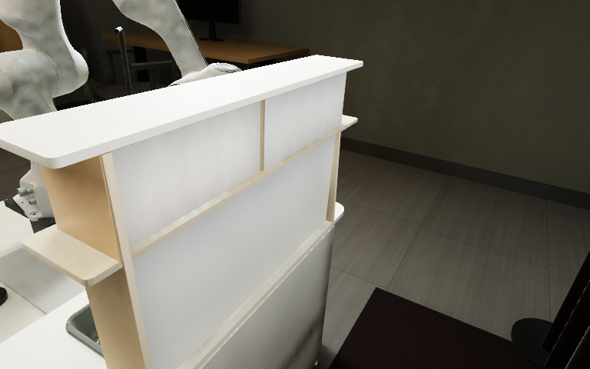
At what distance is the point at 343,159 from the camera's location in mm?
2831

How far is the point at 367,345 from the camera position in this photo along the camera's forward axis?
1324mm

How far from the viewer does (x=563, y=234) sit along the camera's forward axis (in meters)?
2.05

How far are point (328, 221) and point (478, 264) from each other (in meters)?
1.12

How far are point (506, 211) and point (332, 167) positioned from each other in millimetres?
1764

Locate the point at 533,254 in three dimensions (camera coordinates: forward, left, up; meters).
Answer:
(1.872, -1.178, -0.343)

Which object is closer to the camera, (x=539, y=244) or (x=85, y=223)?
(x=85, y=223)

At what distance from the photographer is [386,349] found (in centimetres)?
131.3

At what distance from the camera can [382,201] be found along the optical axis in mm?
2283

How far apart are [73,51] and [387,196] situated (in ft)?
6.11

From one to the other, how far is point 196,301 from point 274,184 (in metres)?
0.25

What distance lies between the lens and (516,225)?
210.6cm

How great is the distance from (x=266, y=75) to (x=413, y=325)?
1.14m

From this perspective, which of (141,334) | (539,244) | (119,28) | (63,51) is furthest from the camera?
(539,244)

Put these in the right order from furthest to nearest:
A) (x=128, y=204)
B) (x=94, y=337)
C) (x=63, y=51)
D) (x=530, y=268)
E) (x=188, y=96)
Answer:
1. (x=530, y=268)
2. (x=63, y=51)
3. (x=94, y=337)
4. (x=188, y=96)
5. (x=128, y=204)

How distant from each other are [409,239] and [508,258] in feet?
1.52

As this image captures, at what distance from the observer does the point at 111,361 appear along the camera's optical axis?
1.792 feet

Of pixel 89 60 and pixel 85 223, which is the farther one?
pixel 89 60

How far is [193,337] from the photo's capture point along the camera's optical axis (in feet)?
2.01

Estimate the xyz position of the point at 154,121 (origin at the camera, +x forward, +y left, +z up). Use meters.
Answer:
(0.420, 0.156, 0.070)

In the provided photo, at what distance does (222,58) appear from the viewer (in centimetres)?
231.1

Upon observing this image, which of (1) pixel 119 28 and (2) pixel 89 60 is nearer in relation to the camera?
(1) pixel 119 28

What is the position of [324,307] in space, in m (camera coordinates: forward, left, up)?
(1.133, -0.088, -0.368)
